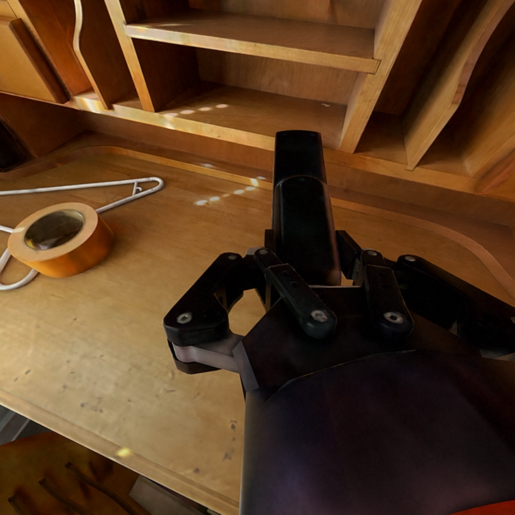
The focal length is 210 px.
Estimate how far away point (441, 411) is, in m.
0.03
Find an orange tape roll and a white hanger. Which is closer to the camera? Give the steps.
Orange tape roll: at (48, 227), depth: about 33.5 cm
White hanger: at (145, 192), depth: about 42.3 cm
Depths: 33.5 < 42.3
Closer: orange tape roll
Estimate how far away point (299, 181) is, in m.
0.18
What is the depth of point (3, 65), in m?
0.28
